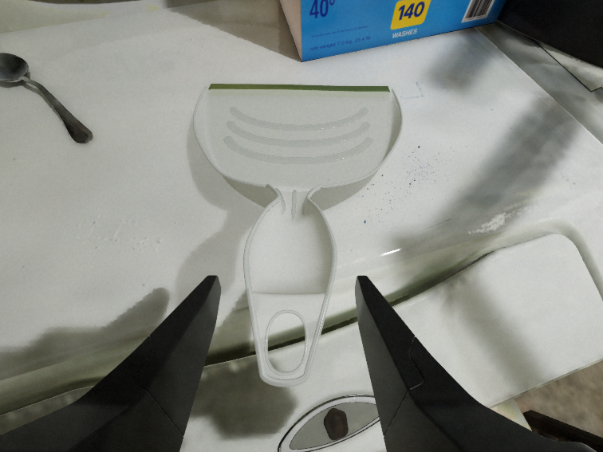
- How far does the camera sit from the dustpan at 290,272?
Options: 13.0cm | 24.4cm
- 13.0cm
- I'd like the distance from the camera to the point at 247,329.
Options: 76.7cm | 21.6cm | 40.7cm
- 21.6cm
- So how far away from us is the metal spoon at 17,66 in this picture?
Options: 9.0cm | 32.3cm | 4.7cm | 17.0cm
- 32.3cm
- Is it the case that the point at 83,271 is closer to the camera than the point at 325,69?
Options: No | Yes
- Yes
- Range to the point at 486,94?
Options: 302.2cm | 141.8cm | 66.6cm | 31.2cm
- 31.2cm
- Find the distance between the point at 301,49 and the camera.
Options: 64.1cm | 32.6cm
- 32.6cm
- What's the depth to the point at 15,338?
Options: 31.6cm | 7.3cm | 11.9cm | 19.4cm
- 19.4cm
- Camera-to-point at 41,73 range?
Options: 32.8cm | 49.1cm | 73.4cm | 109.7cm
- 32.8cm
